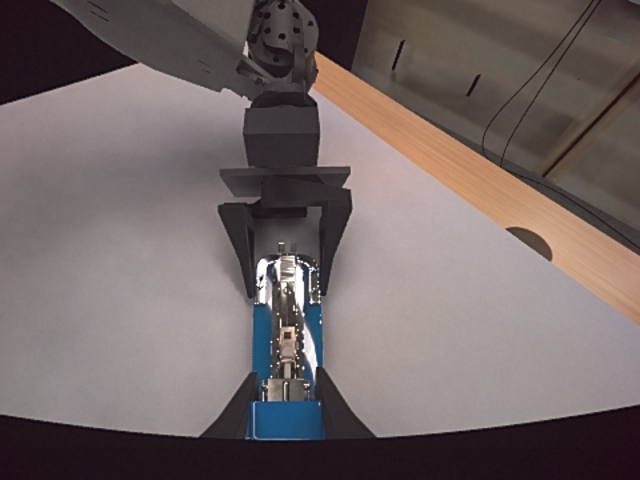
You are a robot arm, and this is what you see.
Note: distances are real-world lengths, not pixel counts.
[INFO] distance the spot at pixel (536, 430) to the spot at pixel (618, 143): 151.6 cm
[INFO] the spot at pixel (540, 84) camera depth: 117.0 cm
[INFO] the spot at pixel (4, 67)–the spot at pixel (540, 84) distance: 193.5 cm
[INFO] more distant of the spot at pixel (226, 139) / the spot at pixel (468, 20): the spot at pixel (468, 20)
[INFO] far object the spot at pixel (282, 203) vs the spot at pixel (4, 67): the spot at pixel (4, 67)
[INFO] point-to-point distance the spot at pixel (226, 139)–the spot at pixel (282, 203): 18.9 cm
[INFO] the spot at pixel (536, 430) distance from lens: 1.5 cm
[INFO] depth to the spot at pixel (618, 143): 112.6 cm
